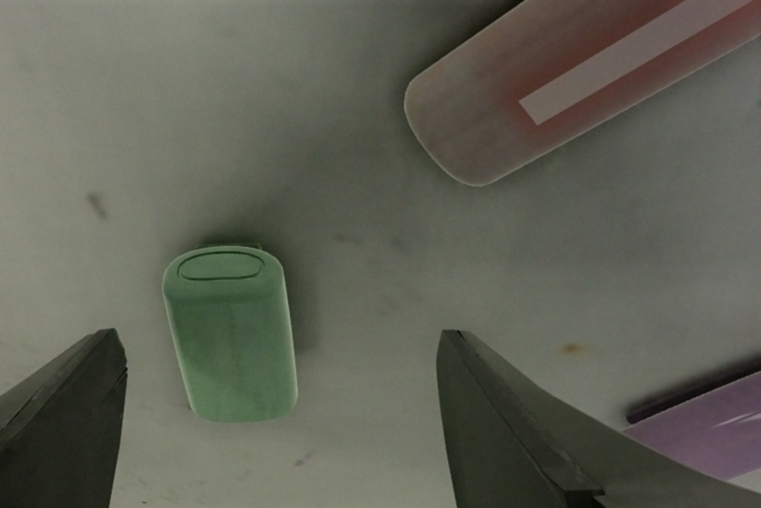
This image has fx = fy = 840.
> Not the length, the width: how wide is the green pen cap at x=216, y=341 in cm? Just the number.
2.3
> Depth of the green pen cap at x=216, y=341 from the viewer in cm? Just the number.
16.1
